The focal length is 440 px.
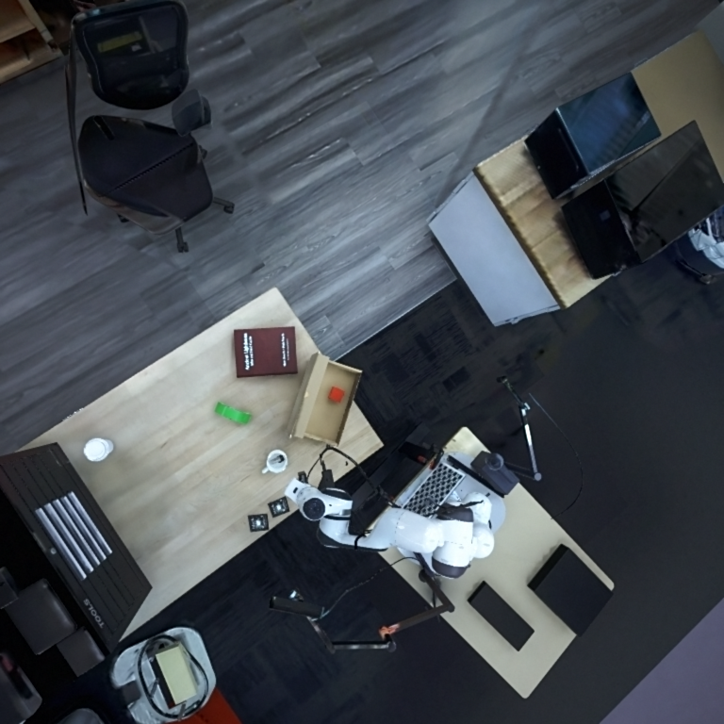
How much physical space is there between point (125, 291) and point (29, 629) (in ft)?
5.948

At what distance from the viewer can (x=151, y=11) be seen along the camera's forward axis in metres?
1.710

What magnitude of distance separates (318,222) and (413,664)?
111.37 inches

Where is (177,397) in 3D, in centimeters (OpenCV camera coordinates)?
(-73.0, 14.0, 173.2)

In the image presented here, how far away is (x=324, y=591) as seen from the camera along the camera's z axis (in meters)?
2.641

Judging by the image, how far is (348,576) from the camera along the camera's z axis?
2673 mm

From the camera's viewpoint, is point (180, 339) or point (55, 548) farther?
point (180, 339)

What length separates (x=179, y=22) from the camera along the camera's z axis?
5.922 ft

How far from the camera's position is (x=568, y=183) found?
1.963 metres

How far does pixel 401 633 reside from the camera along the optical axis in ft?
8.893

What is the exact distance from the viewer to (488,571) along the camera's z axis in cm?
202.4

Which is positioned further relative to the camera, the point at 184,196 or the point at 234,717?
the point at 234,717

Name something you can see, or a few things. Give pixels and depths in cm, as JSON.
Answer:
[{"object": "dark red book", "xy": [261, 343], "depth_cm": 176.9}, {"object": "brown cardboard box", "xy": [307, 412], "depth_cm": 154.1}]

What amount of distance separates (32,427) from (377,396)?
1.952 metres

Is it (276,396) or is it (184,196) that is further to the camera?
(184,196)

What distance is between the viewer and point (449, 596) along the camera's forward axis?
78.12 inches

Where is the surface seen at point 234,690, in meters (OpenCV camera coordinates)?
(-0.734, 1.888, 2.512)

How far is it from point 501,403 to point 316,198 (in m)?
1.808
